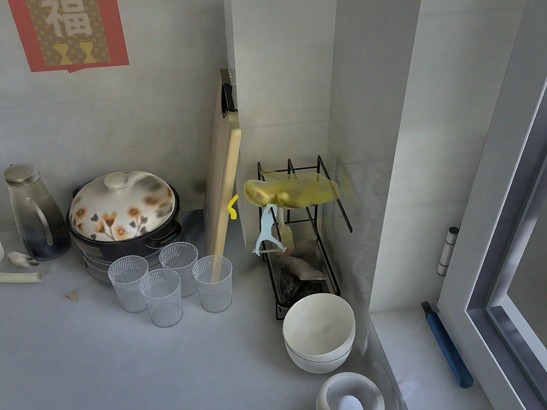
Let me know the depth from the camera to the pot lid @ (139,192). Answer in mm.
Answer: Close to 1037 mm.
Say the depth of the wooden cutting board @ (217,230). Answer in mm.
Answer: About 964 mm from the camera.
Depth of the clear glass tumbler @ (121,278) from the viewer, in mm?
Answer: About 1024 mm from the camera.
